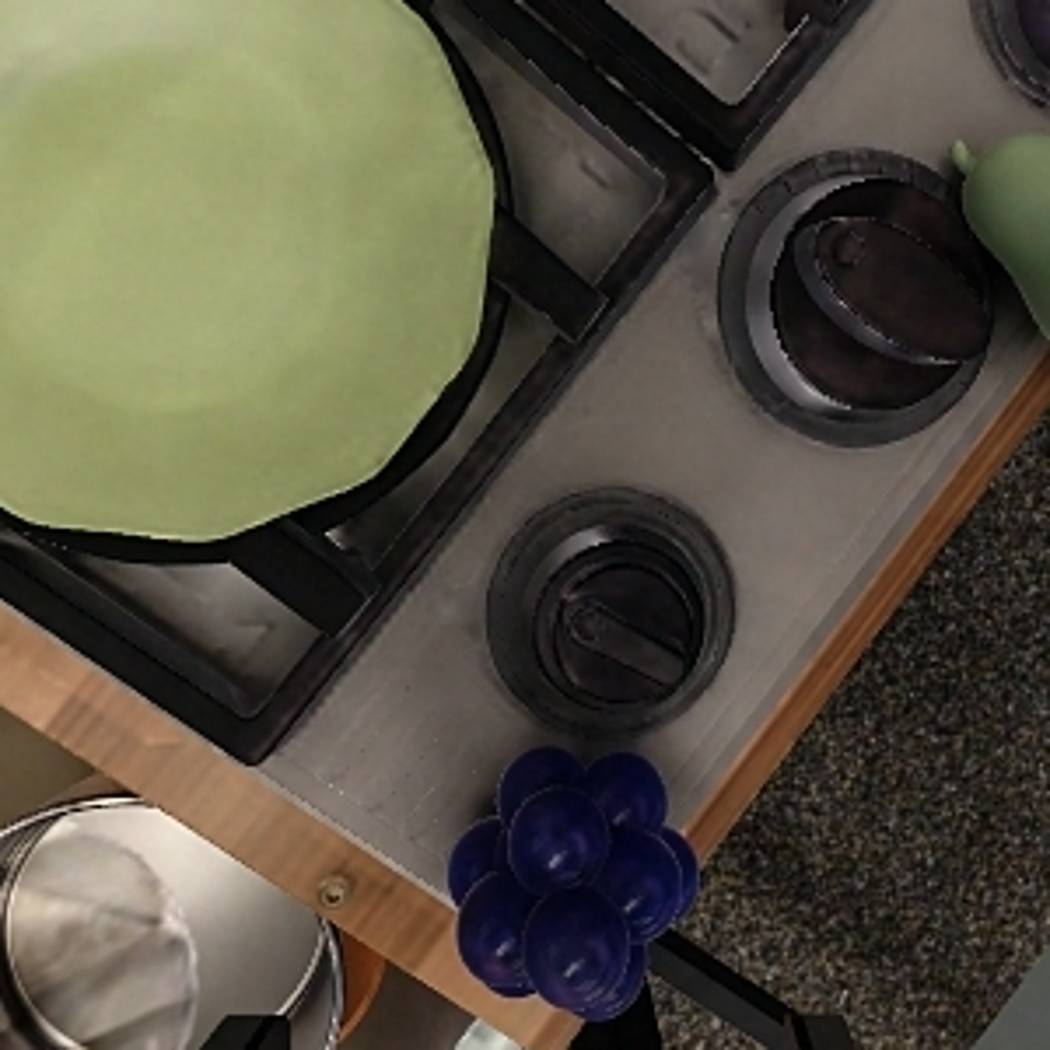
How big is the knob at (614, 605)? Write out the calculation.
True span ≈ 3.5 cm
Edge pixels: (614, 525), (614, 714)
Span in pixels = 714 - 525 = 189 px
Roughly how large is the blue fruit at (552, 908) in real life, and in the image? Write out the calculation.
True span ≈ 4.8 cm
Edge pixels: (500, 995), (643, 757)
Span in pixels = √((643 - 500)² + (995 - 757)²) = 278 px
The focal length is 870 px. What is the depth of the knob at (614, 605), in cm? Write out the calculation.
Depth = focal length · true span / span in pixels = 870 · 3.5 / 189 = 16.1 cm
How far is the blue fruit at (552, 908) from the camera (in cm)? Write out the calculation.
Depth = focal length · true span / span in pixels = 870 · 4.8 / 278 = 15.0 cm
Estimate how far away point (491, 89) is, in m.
0.164
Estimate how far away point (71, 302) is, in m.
0.135
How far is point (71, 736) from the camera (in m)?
0.170
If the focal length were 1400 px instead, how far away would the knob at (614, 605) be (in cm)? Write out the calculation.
Depth = focal length · true span / span in pixels = 1400 · 3.5 / 189 = 25.9 cm
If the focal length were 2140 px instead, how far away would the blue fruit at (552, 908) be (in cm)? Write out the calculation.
Depth = focal length · true span / span in pixels = 2140 · 4.8 / 278 = 36.9 cm
